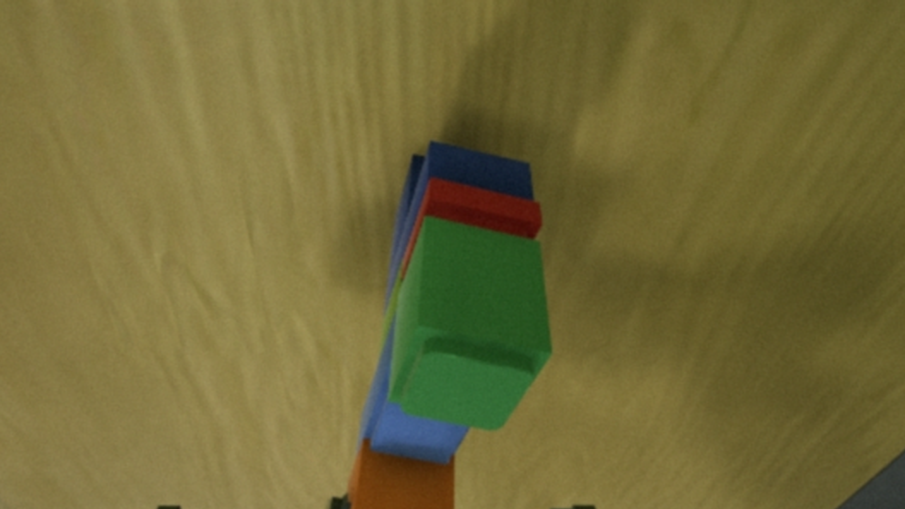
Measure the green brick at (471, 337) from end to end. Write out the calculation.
Physical size: about 5.1 cm
Edge pixels: (455, 423), (492, 231)
Size in the image = sqrt((492 - 455)^2 + (423 - 231)^2) = 196 px
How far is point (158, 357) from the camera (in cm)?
36.1
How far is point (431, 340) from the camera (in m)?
0.147
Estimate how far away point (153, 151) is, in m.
0.258
